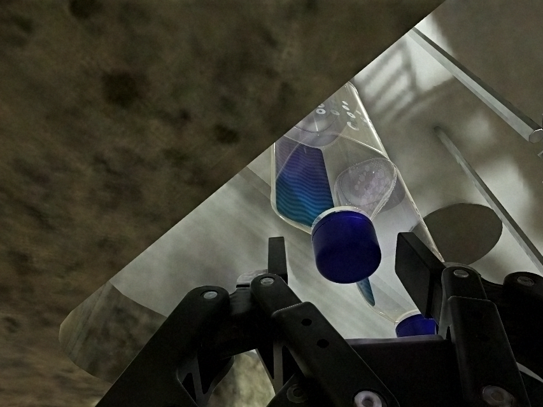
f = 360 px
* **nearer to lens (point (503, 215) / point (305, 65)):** Point (305, 65)
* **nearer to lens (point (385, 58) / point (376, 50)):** Point (376, 50)
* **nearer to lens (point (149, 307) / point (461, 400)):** Point (461, 400)
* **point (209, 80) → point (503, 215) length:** 0.22 m
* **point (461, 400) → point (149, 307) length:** 0.16 m
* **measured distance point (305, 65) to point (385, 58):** 0.24 m
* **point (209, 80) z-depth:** 0.07 m
